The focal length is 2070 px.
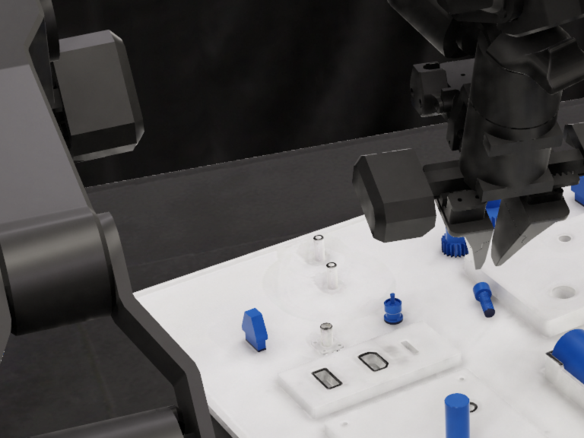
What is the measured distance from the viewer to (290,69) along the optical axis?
256.0cm

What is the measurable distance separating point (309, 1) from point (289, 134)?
0.560 ft

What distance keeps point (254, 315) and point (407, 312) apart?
0.115 m

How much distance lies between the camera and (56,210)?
749 mm

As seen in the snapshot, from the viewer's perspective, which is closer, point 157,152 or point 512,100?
point 512,100

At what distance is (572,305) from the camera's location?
143.7cm

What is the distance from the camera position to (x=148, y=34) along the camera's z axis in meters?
2.489

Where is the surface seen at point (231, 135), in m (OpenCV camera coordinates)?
(-0.075, -0.104, 2.577)

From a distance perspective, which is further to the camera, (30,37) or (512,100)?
(512,100)

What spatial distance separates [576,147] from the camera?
4.475 feet

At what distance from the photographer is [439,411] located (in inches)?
53.01

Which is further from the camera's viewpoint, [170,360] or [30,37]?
[30,37]

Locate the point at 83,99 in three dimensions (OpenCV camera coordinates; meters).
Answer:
(-0.106, -0.061, 1.055)

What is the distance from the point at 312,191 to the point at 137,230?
14.4 centimetres

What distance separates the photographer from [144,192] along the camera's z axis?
5.422ft

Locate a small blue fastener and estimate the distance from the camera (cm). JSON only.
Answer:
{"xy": [484, 294], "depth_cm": 146.3}

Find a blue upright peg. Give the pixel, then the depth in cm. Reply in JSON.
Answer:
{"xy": [452, 411], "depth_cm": 128.2}

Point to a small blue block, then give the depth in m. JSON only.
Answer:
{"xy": [257, 339], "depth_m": 1.427}

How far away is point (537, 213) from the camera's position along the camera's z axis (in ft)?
4.441

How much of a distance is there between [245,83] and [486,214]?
47.97 inches
